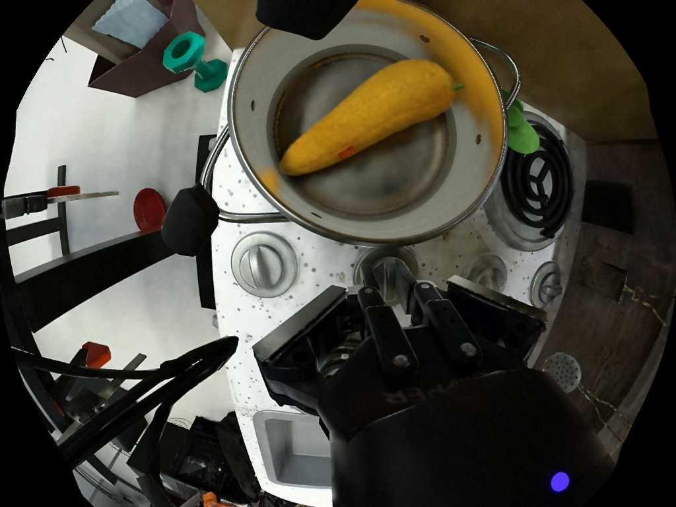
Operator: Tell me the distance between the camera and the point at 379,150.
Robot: 0.144 m
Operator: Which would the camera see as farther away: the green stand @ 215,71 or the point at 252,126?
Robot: The green stand @ 215,71
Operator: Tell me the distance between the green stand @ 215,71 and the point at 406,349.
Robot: 0.911 m
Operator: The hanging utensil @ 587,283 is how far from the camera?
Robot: 0.131 m
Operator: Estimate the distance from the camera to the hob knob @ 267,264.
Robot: 0.170 m
